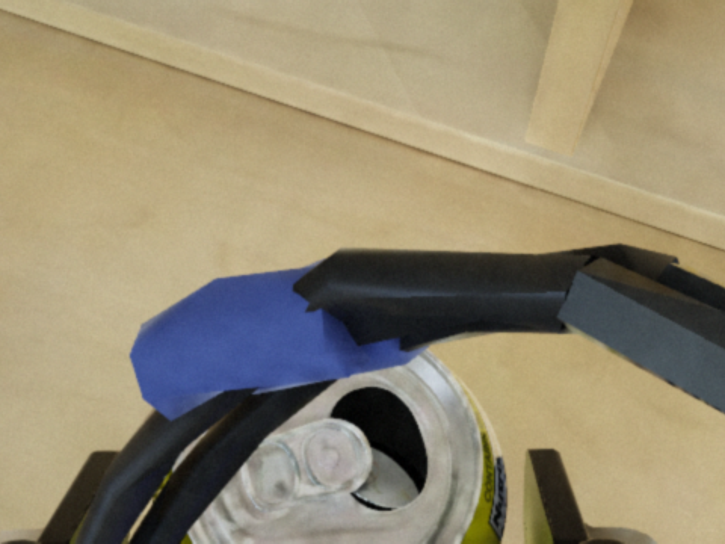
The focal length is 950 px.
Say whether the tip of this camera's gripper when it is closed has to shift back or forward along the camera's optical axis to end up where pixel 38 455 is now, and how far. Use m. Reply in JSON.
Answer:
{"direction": "forward", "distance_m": 0.079}

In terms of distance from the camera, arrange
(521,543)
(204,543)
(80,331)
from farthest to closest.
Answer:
(80,331), (521,543), (204,543)

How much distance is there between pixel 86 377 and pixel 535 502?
0.17 meters

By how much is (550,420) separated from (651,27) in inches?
6.29

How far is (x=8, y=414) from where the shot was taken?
29.9 centimetres

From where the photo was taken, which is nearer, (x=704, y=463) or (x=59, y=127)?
(x=704, y=463)

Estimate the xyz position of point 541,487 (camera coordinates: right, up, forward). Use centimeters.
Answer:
(3.4, -4.1, 18.0)

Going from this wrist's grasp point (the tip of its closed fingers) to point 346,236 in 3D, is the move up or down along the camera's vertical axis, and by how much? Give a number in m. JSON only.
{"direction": "up", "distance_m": 0.056}

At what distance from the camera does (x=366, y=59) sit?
0.35 m

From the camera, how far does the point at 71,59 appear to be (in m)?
0.37

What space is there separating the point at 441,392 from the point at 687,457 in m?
0.15

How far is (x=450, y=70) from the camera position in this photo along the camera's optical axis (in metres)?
0.35

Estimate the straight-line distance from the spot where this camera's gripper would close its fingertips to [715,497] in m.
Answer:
0.14

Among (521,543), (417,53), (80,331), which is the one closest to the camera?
(521,543)

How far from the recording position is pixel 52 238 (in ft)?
1.09

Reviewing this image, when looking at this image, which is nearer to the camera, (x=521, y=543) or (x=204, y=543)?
(x=204, y=543)

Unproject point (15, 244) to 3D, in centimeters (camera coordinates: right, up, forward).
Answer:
(-11.9, 1.0, 33.0)

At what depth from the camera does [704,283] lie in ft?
0.18

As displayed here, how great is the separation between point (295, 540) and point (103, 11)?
26.1 centimetres

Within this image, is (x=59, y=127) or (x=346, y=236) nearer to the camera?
(x=346, y=236)

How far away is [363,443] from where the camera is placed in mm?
167

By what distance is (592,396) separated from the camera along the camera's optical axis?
0.992 feet

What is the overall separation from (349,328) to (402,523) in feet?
0.32

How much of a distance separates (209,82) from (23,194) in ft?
0.26

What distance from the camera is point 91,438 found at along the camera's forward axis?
0.970 ft

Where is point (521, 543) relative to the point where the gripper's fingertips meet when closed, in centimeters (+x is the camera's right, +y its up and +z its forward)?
(5.4, -3.6, 6.6)

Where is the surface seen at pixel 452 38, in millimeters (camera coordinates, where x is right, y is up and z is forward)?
(34, 87, 355)
